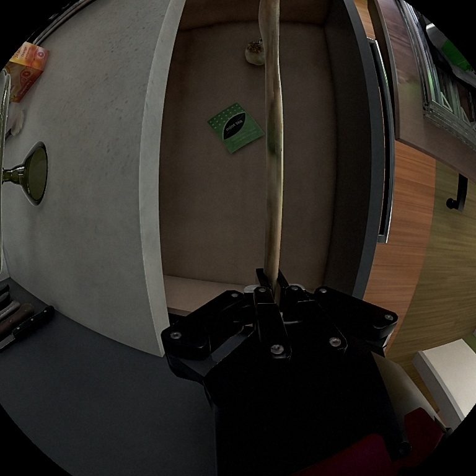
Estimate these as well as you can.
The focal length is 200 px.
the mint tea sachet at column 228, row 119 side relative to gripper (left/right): Left.
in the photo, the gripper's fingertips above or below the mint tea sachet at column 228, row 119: Below.
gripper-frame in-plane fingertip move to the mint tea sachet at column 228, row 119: Left by 4 cm, up by 21 cm.
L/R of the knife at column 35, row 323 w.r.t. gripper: Left.
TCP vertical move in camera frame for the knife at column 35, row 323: Down.
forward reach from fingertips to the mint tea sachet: 21 cm.
